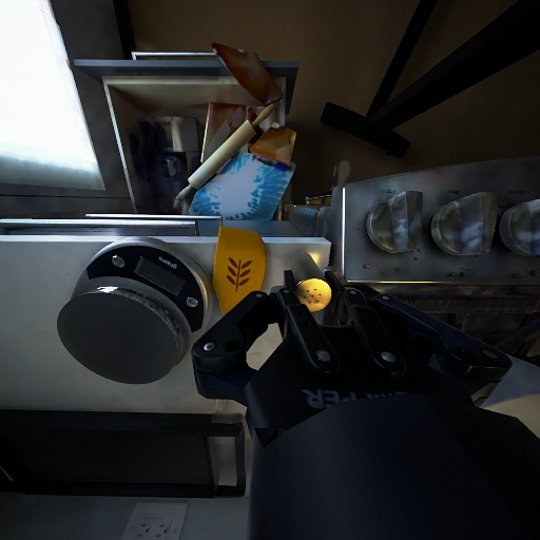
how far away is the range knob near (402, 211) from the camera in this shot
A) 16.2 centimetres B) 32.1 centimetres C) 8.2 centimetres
A)

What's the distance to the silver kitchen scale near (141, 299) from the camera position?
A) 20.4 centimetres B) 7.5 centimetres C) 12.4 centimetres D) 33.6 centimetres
A)

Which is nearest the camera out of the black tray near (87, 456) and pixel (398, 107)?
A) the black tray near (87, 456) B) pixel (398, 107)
A)

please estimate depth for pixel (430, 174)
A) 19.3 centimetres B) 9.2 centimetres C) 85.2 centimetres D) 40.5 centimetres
A)

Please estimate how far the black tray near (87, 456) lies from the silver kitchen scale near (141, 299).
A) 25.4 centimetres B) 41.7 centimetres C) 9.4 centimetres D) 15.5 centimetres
B)

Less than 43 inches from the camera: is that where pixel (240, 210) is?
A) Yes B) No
A)

